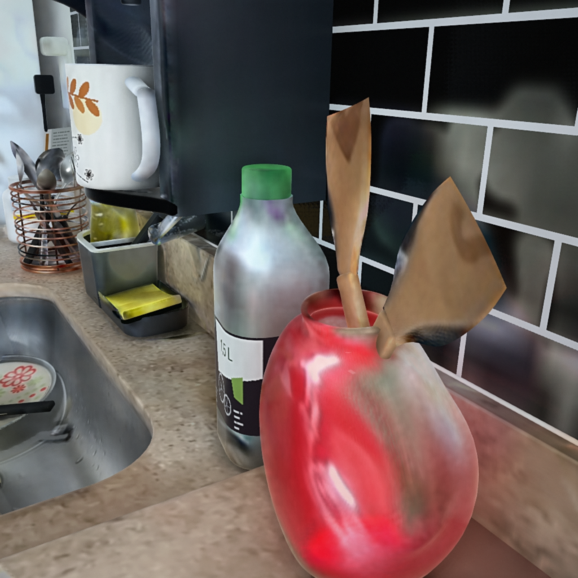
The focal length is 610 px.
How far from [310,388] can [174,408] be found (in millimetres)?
263

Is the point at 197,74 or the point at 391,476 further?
the point at 197,74

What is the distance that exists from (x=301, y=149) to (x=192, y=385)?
262mm

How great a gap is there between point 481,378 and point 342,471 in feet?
0.444

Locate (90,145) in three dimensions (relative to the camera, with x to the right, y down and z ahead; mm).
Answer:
(-154, -111, 470)

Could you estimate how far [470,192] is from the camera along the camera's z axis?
38.4cm

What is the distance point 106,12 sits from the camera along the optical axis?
20.58 inches

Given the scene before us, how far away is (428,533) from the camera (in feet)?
0.977

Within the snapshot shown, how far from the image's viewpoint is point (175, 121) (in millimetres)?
426

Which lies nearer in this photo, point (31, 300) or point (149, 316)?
point (149, 316)

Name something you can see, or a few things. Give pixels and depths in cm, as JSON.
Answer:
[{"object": "spoon", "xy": [44, 179], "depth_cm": 86.4}, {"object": "dark grey sink caddy", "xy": [119, 272], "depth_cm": 78.1}, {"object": "wooden utensil", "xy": [347, 197], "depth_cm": 37.2}, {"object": "white printed mug", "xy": [125, 160], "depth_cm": 47.2}]

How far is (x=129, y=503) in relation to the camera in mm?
439

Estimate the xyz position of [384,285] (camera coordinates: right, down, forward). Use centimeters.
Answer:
(7.4, -0.2, 47.1)

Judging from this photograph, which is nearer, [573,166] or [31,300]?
[573,166]

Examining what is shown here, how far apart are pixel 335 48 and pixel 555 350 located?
281 millimetres

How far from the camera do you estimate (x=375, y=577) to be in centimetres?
31.8

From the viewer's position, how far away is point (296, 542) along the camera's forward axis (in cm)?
34.1

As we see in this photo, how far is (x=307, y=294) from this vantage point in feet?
1.430
